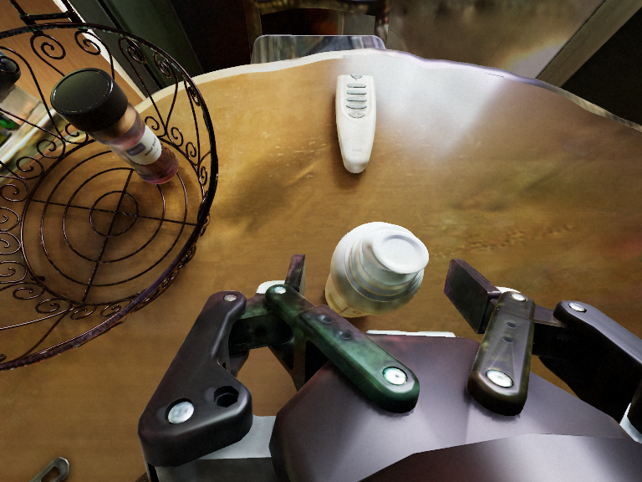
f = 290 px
From where this photo was taken, how far away is the small bottle @ (161, 166)?
(1) 31 centimeters (2) 48 centimeters
(1) 31 centimeters
Need depth of the white remote control @ (355, 152) from the camera.
(1) 23 centimeters (2) 34 centimeters
(2) 34 centimeters
Give me the range from the camera to the dark wire basket @ (19, 362).
(1) 38 centimeters (2) 5 centimeters (3) 10 centimeters (4) 19 centimeters
(4) 19 centimeters
Identify whichever of pixel (560, 218) and pixel (475, 423) lies farther from the camera.
(1) pixel (475, 423) (2) pixel (560, 218)
(2) pixel (560, 218)
From the camera's point of view, is pixel (363, 248) or pixel (5, 77) farther away?
(1) pixel (363, 248) (2) pixel (5, 77)
(2) pixel (5, 77)
How big is the depth gap between pixel (635, 88) and pixel (428, 435)?
(1) 35 centimeters (2) 66 centimeters (3) 242 centimeters (4) 127 centimeters
(2) 66 centimeters
